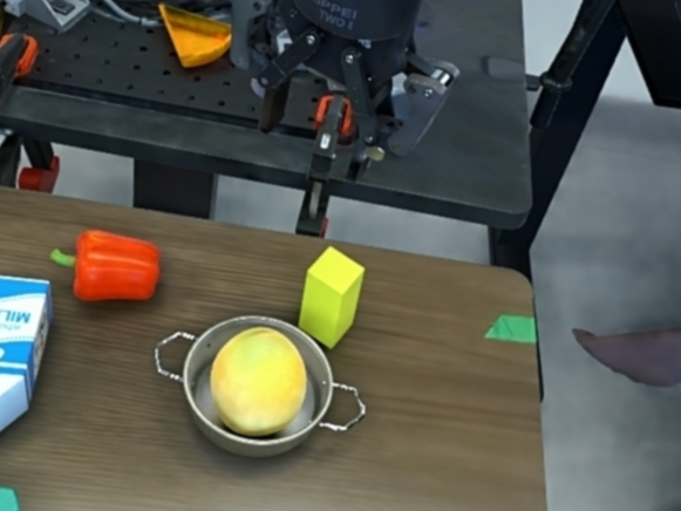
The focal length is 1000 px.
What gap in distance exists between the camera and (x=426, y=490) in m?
0.67

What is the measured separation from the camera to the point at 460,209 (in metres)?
0.83

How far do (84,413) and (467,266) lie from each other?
12.50 inches

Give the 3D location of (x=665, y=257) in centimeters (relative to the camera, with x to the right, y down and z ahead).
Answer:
(60.2, 0.3, 184.0)

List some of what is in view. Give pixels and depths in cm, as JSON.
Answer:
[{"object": "bell pepper", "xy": [101, 270], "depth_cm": 69.8}, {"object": "milk carton", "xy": [16, 348], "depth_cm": 64.6}, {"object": "wedge tray", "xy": [192, 38], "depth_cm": 88.6}, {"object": "yellow block", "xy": [325, 278], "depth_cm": 69.5}]

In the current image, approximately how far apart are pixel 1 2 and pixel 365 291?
42.5cm

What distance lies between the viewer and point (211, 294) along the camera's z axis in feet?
2.45

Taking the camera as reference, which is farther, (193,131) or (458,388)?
(193,131)

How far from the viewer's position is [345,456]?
677 millimetres

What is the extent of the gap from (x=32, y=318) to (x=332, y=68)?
0.26 m

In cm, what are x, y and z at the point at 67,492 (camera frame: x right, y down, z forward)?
(-16.8, 14.6, 63.1)

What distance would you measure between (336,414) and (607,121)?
60.65 inches

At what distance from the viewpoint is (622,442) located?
1557 mm

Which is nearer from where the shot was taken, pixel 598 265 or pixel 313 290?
pixel 313 290

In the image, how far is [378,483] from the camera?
2.191 ft

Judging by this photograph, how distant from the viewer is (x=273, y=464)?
66.5 cm

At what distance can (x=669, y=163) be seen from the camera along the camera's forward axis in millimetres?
2020

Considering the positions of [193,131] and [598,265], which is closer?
[193,131]
